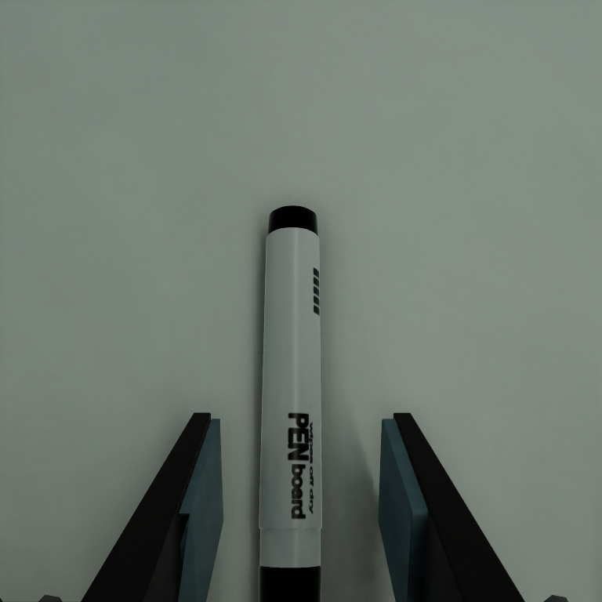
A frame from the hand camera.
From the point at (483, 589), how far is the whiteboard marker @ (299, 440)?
Somewhere around 7.3 centimeters.

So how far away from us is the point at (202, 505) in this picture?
About 11.3 centimeters.

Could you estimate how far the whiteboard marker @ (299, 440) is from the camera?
Looks like 14.8 centimeters.

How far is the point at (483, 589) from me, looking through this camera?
8.0 centimeters from the camera.

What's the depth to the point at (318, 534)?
14.4 centimeters.

